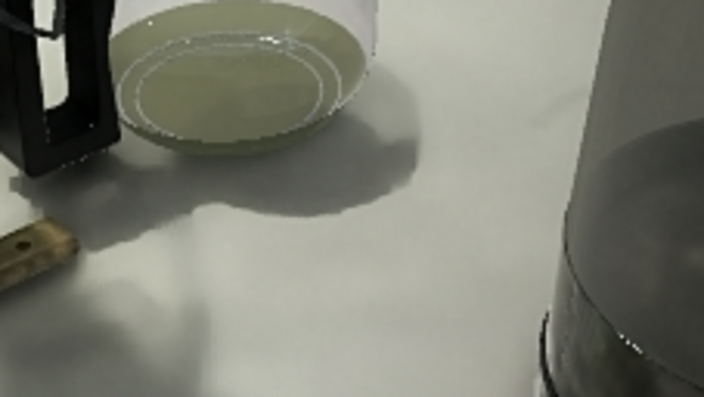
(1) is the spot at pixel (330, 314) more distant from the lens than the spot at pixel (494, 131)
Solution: No.
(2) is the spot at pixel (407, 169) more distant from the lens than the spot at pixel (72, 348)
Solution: Yes.
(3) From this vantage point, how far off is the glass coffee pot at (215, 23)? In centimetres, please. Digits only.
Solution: 53.0
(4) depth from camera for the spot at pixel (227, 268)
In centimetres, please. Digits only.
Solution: 51.8
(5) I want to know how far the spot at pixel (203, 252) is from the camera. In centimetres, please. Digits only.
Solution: 52.5
